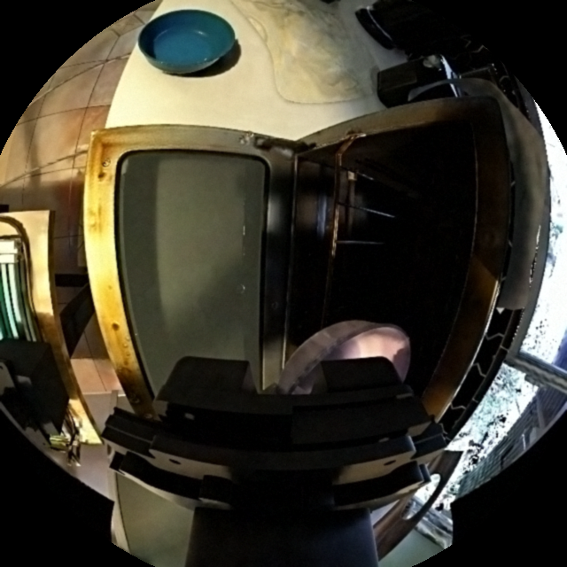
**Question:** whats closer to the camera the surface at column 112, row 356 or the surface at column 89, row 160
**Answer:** the surface at column 89, row 160

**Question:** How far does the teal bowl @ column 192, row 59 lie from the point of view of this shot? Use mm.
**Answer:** ~144 millimeters

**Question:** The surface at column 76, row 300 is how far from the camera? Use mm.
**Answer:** ~438 millimeters

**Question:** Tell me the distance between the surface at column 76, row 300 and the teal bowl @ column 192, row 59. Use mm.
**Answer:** ~685 millimeters

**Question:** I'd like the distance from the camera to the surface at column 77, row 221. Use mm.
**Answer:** ~695 millimeters

